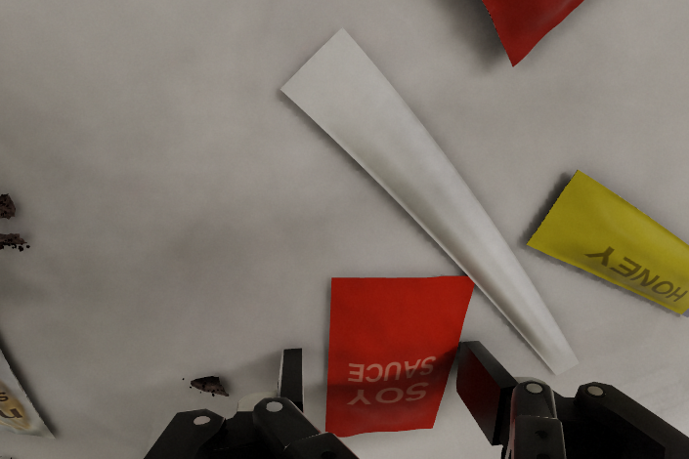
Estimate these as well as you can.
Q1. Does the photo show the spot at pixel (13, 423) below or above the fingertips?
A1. below

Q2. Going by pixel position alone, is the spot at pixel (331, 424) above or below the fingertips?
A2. below

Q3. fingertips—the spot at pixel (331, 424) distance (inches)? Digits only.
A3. 1.5

